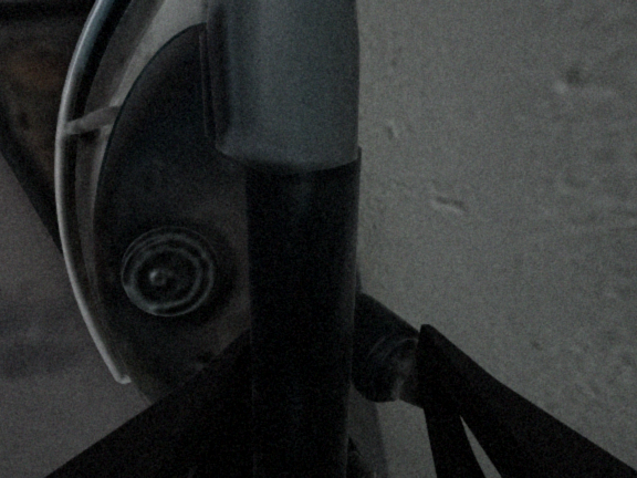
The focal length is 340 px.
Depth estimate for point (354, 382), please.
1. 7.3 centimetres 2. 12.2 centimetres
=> 2
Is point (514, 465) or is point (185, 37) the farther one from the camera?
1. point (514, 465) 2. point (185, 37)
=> 2
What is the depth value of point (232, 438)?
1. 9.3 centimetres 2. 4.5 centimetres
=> 1
